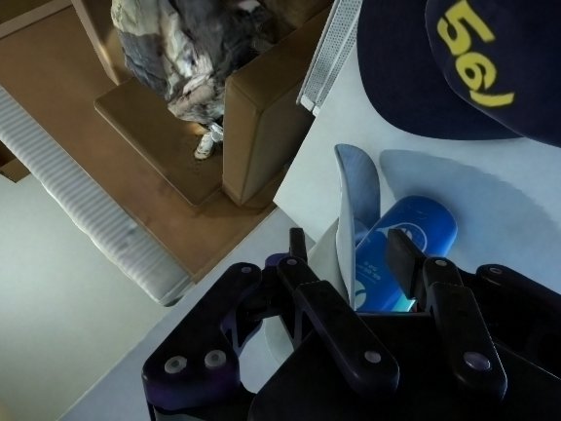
the spot at pixel <46, 121> depth estimate: 121.1 cm
direct distance the spot at pixel <474, 308>–the spot at pixel <155, 402>: 9.2 cm
the spot at pixel <46, 121> to the spot at pixel <188, 115> straight line: 69.0 cm
measured depth of the spot at pixel <474, 308>: 8.9 cm
true distance the spot at pixel <308, 123> to the spot at pixel <499, 329>: 96.8 cm
depth at the spot at pixel <250, 146>: 74.2 cm
the spot at pixel <499, 329> or the spot at pixel <155, 402> nearer camera: The spot at pixel <155, 402>
